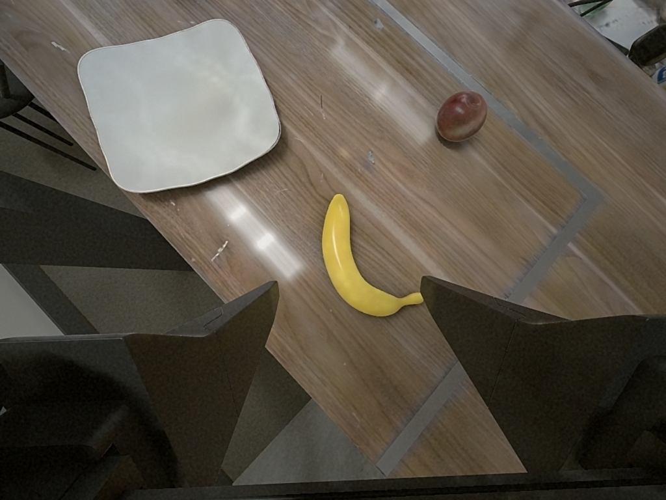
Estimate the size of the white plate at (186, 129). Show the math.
Real size: about 21.2 cm
Edges: (96, 131), (264, 80)
Size in the image = sqrt((264 - 96)^2 + (131 - 80)^2) = 176 px
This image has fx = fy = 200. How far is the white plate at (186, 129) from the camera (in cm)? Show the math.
Depth = focal length * real size / size in the image = 200 * 21.2 / 176 = 24.1 cm
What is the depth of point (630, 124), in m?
0.321
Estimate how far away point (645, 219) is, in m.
0.299
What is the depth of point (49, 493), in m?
0.031
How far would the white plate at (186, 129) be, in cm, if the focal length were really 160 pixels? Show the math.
Depth = focal length * real size / size in the image = 160 * 21.2 / 176 = 19.3 cm
